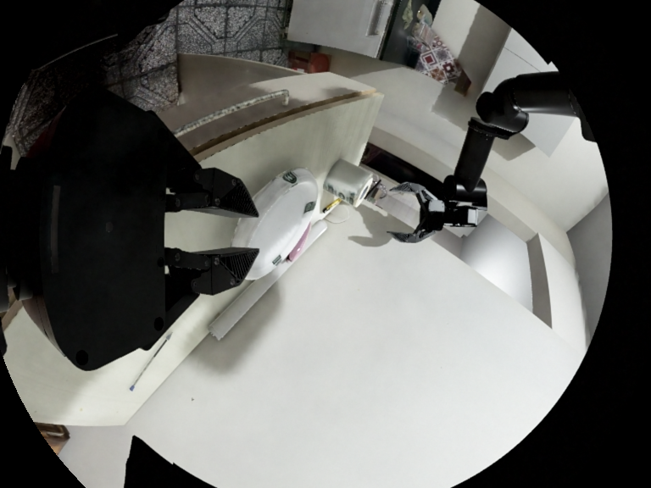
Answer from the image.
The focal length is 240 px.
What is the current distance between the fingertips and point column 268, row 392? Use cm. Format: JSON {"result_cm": 37.1}
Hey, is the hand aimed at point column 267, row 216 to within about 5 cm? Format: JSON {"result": true}
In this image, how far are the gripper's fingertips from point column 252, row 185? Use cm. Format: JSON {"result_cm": 13.4}
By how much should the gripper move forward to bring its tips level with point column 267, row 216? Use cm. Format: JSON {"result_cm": 11.9}
